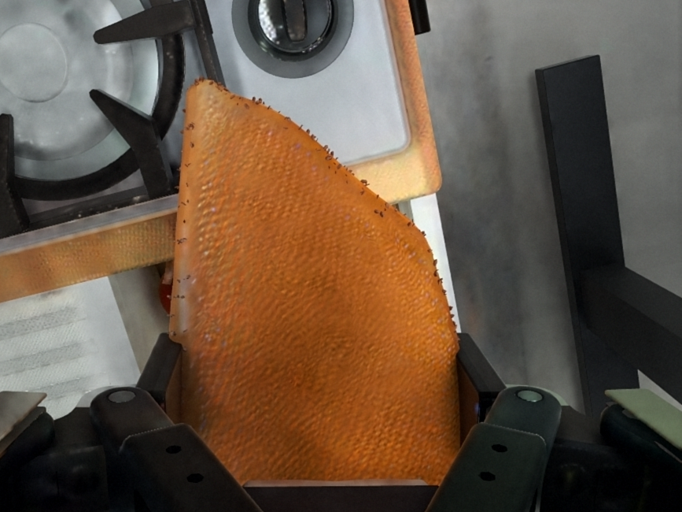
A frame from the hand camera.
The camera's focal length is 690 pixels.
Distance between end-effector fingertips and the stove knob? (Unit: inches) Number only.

5.7

